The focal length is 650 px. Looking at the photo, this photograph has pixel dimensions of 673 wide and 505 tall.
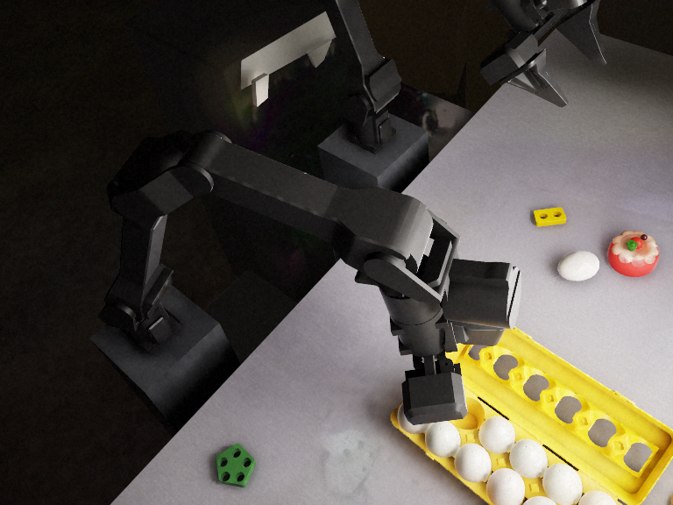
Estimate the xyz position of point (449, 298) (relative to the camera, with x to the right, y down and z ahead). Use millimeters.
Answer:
(102, 41, 582)

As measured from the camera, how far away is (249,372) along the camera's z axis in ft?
2.898

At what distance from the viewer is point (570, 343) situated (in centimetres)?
84.3

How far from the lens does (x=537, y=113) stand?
1124mm

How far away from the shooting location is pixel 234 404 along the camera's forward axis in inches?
33.70

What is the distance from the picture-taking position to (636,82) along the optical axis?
3.732 feet

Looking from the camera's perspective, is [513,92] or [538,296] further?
[513,92]

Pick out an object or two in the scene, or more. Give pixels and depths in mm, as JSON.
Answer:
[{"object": "loose white egg", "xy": [577, 265], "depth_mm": 873}, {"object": "green pentagon block", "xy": [236, 465], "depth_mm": 793}]

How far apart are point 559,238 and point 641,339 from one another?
0.189 m

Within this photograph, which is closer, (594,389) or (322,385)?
(594,389)

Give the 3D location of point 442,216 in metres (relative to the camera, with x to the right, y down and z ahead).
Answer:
(0.166, -0.055, 1.008)

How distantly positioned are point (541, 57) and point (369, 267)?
0.333 m

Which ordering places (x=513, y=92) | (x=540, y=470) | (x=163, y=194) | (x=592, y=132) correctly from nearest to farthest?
(x=163, y=194) < (x=540, y=470) < (x=592, y=132) < (x=513, y=92)

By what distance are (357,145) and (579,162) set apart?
37.0cm

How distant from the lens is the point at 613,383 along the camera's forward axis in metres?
0.800

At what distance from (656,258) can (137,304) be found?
0.692 metres

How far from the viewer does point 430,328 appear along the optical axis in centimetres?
64.0

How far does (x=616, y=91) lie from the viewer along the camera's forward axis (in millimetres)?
1131
